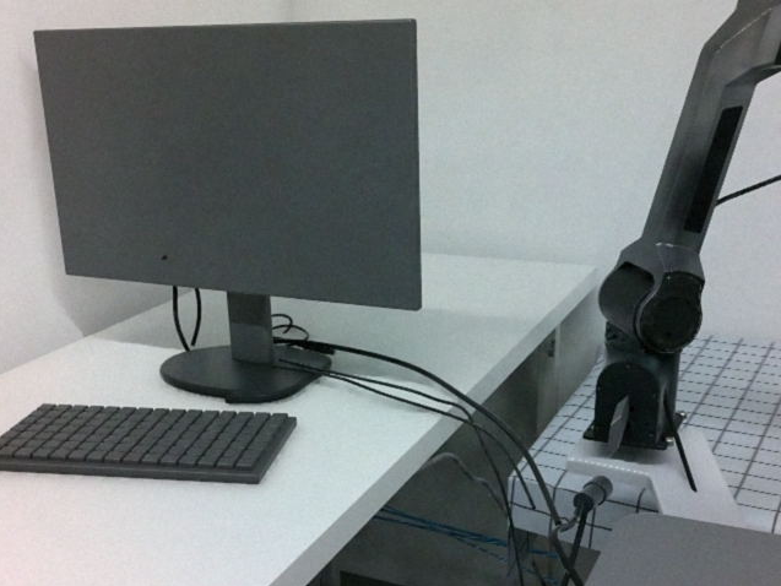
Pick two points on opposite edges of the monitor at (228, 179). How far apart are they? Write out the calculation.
Physical size ≈ 41.5 cm
Edges: (224, 24), (236, 403)
Apparent size = √((236 - 224)² + (403 - 24)²) = 379 px
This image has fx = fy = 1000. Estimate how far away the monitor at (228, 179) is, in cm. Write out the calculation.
Depth = focal length × physical size / apparent size = 1000 × 41.5 / 379 = 109.5 cm
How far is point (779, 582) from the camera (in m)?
0.649
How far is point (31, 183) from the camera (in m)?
1.279
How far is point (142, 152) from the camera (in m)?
1.166
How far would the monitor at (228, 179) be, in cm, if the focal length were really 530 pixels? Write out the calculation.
Depth = focal length × physical size / apparent size = 530 × 41.5 / 379 = 58.0 cm
